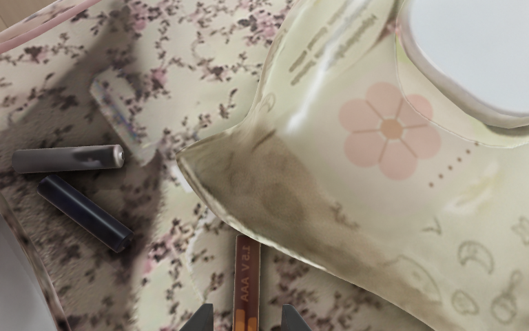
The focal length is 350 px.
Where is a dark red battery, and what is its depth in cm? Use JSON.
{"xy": [241, 300], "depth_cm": 13.5}
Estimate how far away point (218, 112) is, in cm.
16.4
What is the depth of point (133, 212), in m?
0.152
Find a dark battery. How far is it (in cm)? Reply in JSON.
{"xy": [89, 218], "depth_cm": 14.0}
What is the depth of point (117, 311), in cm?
14.1
